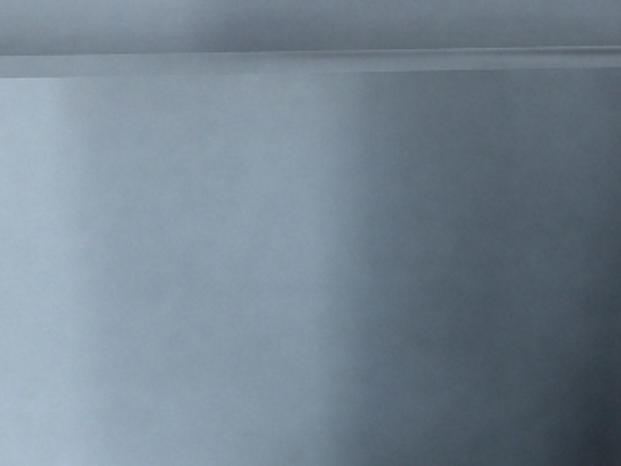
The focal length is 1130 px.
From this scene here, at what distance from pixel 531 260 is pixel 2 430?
0.034 meters

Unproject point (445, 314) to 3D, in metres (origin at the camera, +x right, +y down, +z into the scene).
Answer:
(0.008, 0.005, 0.069)

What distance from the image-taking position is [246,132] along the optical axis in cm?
6.6

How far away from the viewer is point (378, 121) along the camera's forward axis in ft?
0.218

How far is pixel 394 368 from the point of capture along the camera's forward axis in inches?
2.74

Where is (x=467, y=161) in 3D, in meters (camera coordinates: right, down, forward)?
(0.009, -0.004, 0.067)

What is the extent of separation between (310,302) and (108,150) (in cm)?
1.5

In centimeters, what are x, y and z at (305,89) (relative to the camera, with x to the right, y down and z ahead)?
(0.0, -0.8, 6.6)

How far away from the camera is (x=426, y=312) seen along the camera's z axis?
2.71 inches

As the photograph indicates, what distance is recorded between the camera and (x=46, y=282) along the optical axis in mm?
67

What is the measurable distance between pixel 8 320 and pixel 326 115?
0.074 feet

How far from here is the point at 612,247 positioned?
0.226 ft

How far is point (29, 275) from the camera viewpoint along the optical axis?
67 mm

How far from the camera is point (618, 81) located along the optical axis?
0.067m

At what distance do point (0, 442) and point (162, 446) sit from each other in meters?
0.010

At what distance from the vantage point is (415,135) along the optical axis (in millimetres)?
67
